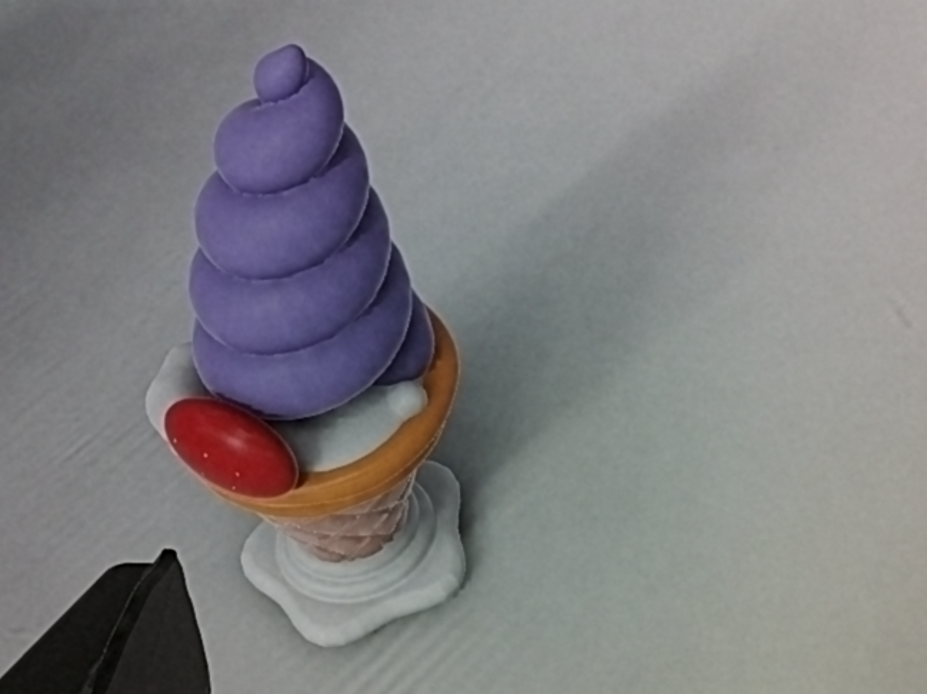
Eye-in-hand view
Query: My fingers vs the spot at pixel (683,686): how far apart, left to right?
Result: Roughly 1.8 centimeters right.
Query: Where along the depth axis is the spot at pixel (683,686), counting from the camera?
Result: About 25.2 centimeters.
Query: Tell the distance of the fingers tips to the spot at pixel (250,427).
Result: Roughly 12.8 centimeters.
